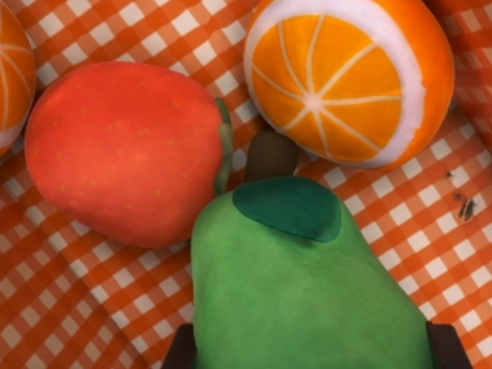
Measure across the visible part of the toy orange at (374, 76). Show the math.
Real size ≈ 5.5 cm
Edge pixels: (253, 15), (446, 112)
Size in pixels = √((446 - 253)² + (112 - 15)²) = 216 px
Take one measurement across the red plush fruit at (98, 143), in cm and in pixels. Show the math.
Real size ≈ 5.2 cm
Edge pixels: (26, 126), (228, 176)
Size in pixels = √((228 - 26)² + (176 - 126)²) = 208 px
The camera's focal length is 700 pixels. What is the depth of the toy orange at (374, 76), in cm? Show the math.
Distance = focal length · real size / size in pixels = 700 · 5.5 / 216 = 17.8 cm
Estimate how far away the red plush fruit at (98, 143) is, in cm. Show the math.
Distance = focal length · real size / size in pixels = 700 · 5.2 / 208 = 17.5 cm
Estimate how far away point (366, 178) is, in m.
0.214
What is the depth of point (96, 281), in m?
0.220
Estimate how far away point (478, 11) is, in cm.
16.0
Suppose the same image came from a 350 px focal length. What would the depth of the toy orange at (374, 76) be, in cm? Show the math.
Distance = focal length · real size / size in pixels = 350 · 5.5 / 216 = 8.9 cm
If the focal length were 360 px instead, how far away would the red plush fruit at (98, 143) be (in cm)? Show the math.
Distance = focal length · real size / size in pixels = 360 · 5.2 / 208 = 9.0 cm
